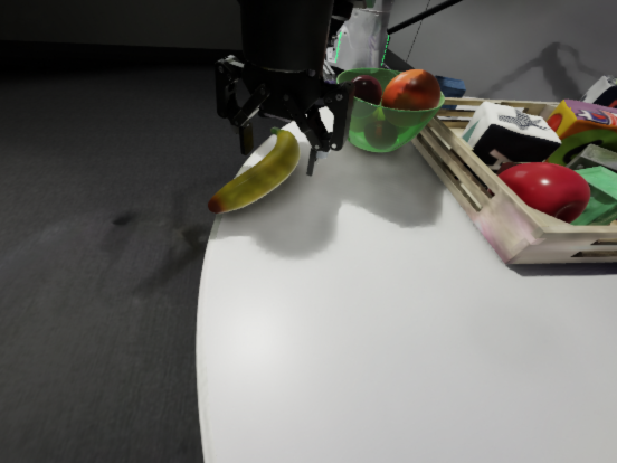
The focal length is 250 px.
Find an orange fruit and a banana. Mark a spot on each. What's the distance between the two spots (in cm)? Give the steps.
Orange fruit: pixel (420, 93), depth ≈ 30.8 cm
Banana: pixel (290, 150), depth ≈ 31.7 cm
Difference in the image plane ≈ 17.4 cm
Depth difference = 31.7 - 30.8 = 0.9 cm
Distance = √(difference in the image plane² + depth difference²) = √(17.4² + 0.9²) = 17.4 cm
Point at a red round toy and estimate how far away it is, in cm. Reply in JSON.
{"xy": [568, 202], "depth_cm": 24.1}
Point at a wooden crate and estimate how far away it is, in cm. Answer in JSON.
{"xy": [556, 243], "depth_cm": 23.9}
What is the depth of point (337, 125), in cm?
24.2
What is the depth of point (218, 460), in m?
0.15
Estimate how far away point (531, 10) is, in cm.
101.9
